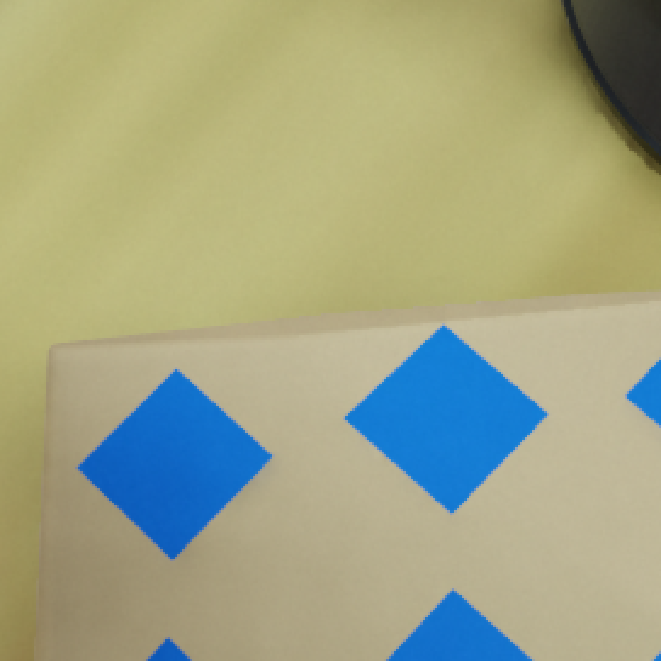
The z-distance from the camera to the spot at (599, 555) is 0.102m.
The distance between the lens and the spot at (465, 336) is 0.109m.
In camera coordinates, the spot at (149, 428) has a depth of 0.107m.
In this image, the depth of the spot at (360, 506) is roughly 0.104m.
The distance separating the spot at (599, 555) and the spot at (57, 171) is roughly 0.100m.
The nearer to the camera, of the spot at (57, 171) and the spot at (256, 540), is the spot at (256, 540).
